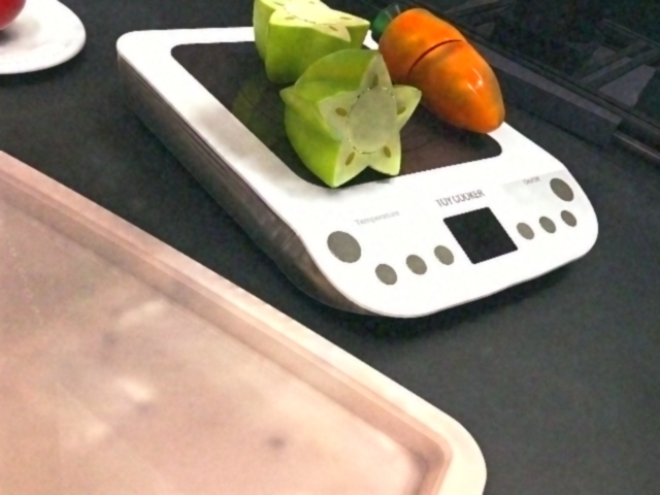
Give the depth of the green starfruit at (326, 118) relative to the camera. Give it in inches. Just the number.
10

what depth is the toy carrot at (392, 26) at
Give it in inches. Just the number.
14

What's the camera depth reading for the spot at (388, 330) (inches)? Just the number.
11

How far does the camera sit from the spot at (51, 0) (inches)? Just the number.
15

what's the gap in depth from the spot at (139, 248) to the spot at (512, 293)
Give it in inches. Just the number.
2

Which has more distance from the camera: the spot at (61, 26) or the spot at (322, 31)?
spot at (61, 26)

